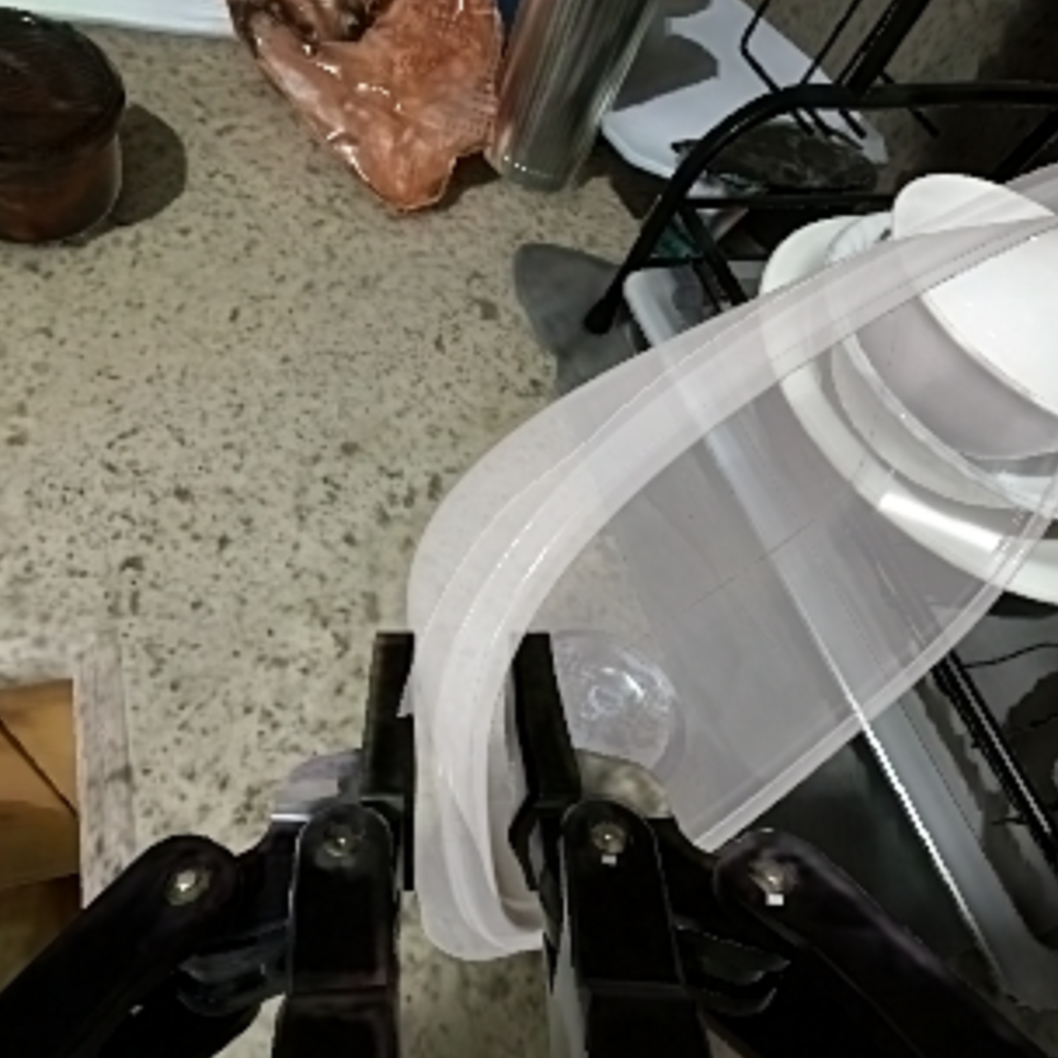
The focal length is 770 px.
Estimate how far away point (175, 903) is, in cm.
8.9
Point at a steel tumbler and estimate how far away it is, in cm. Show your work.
Position in the image: (579, 64)
Edges: (511, 31), (622, 82)
Apparent span = √((622 − 511)² + (82 − 31)²) = 122 px
Real span ≈ 6.9 cm
Depth = focal length × real span ÷ apparent span = 770 × 6.9 ÷ 122 = 43.5 cm
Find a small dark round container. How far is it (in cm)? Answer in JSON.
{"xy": [33, 92], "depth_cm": 35.4}
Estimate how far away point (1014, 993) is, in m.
0.281
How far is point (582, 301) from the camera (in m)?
0.459
